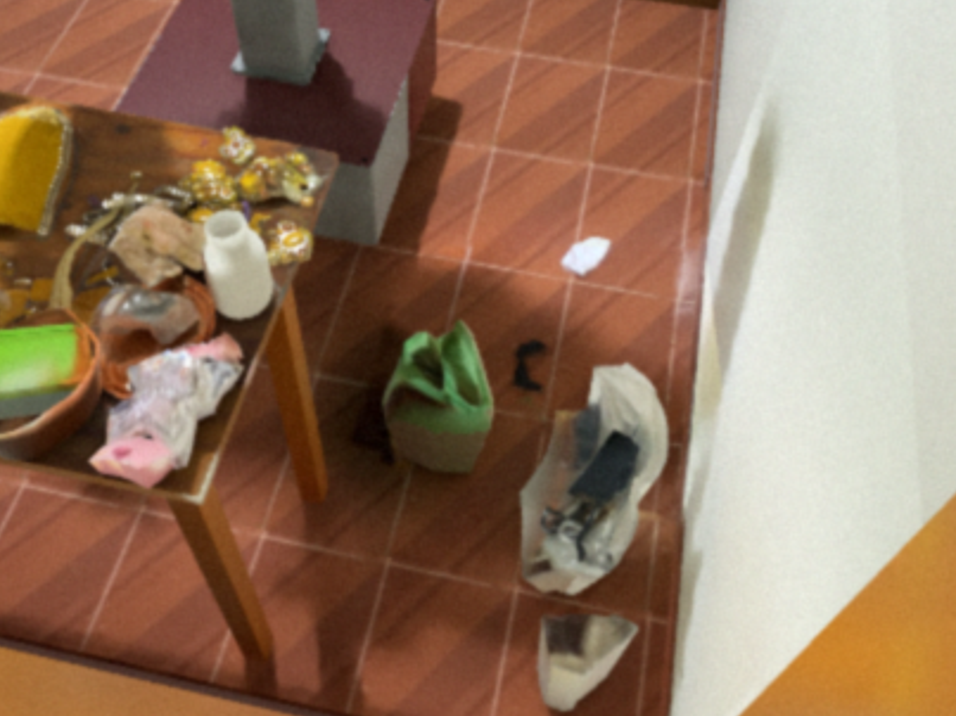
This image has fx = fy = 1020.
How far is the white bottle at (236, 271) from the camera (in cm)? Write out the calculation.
True span ≈ 13.4 cm
Edges: (224, 211), (246, 317)
Apparent span = √((246 − 224)² + (317 − 211)²) = 108 px
Depth = focal length × true span ÷ apparent span = 1020 × 13.4 ÷ 108 = 126.6 cm
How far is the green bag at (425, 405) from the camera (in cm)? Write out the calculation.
True span ≈ 20.6 cm
Edges: (384, 417), (489, 388)
Apparent span = √((489 − 384)² + (417 − 388)²) = 109 px
Depth = focal length × true span ÷ apparent span = 1020 × 20.6 ÷ 109 = 192.8 cm
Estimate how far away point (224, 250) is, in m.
1.167
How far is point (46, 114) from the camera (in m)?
1.380
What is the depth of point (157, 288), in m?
1.261
